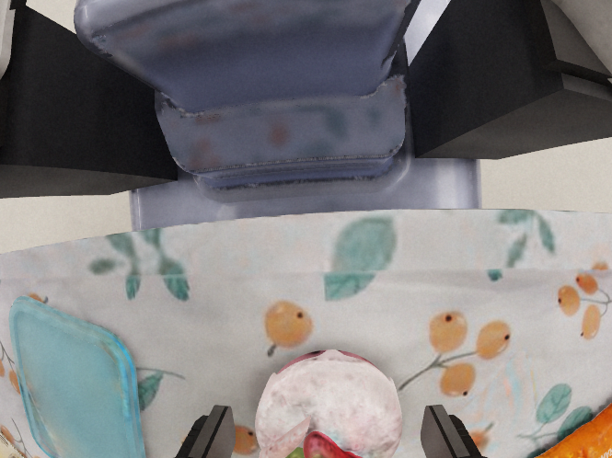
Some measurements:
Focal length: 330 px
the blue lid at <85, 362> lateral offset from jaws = Left 14.5 cm
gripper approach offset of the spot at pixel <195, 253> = 2.1 cm
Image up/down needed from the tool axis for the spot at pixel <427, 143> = Up
